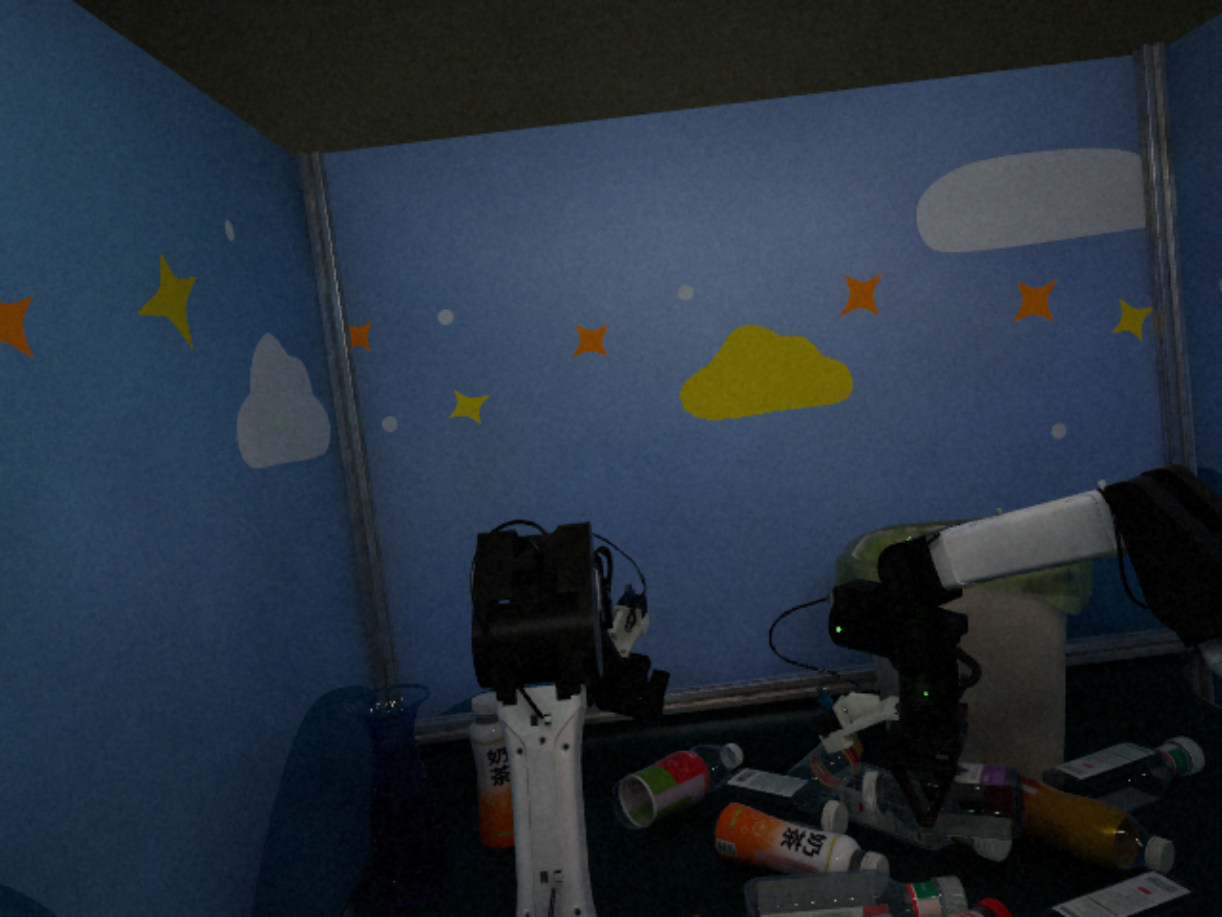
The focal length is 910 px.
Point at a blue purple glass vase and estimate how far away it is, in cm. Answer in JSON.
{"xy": [398, 877], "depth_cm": 98.3}
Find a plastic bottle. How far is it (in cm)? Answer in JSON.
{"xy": [688, 768], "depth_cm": 113.9}
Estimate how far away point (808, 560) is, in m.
1.362
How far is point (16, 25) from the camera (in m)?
0.692
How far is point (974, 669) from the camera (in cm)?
83.8
